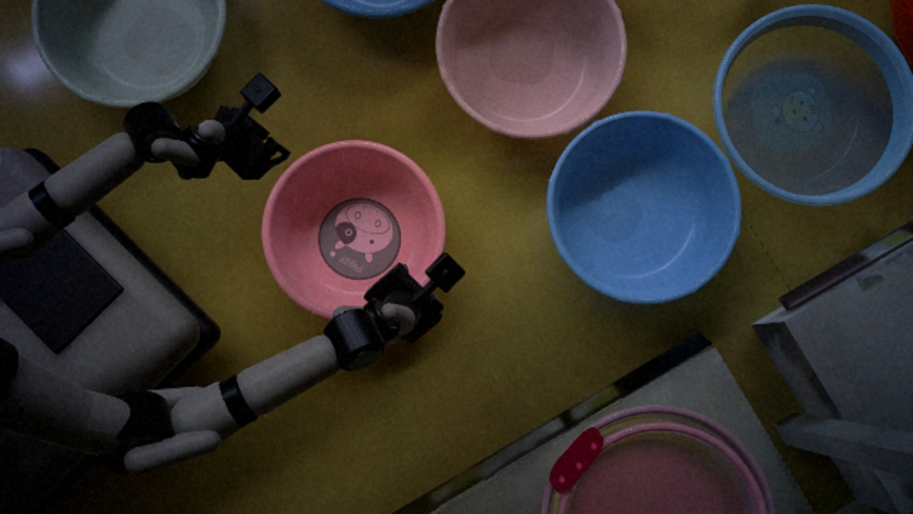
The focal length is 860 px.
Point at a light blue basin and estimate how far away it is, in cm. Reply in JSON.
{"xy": [645, 220], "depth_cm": 164.4}
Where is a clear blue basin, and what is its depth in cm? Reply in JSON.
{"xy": [840, 83], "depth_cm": 167.6}
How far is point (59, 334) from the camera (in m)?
1.389
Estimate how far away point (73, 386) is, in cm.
95.6
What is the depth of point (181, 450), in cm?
101.3
